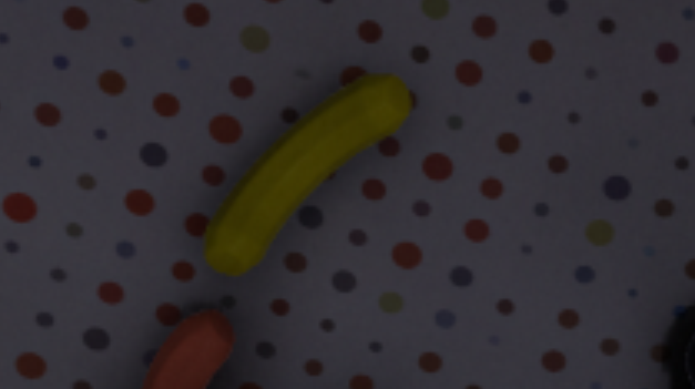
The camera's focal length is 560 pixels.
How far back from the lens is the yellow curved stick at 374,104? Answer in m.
0.157

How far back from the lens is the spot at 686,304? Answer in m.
0.199

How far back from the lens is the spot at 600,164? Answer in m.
0.193

